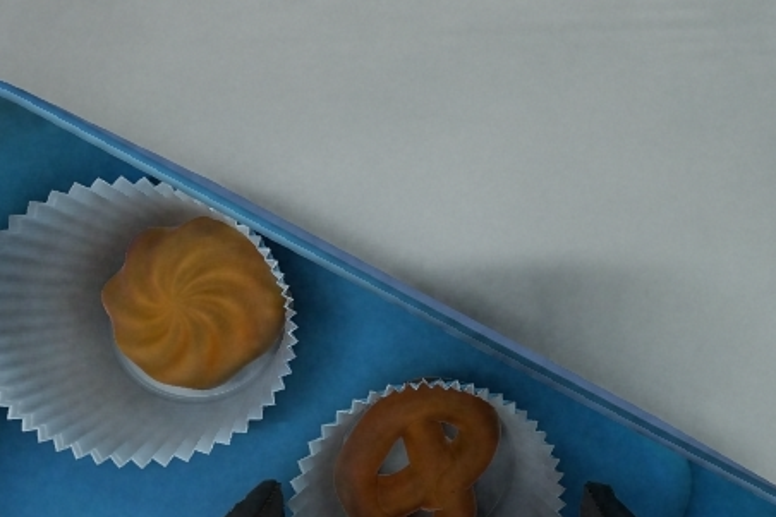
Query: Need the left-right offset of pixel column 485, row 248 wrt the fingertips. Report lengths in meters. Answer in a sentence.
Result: Seen from the wrist camera, pixel column 485, row 248 is offset from the fingertips by 0.015 meters right.
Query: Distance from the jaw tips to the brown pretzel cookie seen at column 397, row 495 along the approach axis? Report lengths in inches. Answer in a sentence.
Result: The brown pretzel cookie seen at column 397, row 495 lies ahead of the gripper tips, along the gripper axis, by 0.4 inches.
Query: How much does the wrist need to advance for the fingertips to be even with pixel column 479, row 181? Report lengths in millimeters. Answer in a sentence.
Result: Looking down the gripper's axis, the fingertips are behind pixel column 479, row 181 by 58 millimeters.
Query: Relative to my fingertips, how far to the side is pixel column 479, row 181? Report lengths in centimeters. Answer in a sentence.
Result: Measured left/right from the fingertips, pixel column 479, row 181 sits 1.3 centimeters right.
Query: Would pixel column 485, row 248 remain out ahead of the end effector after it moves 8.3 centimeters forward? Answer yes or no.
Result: No.
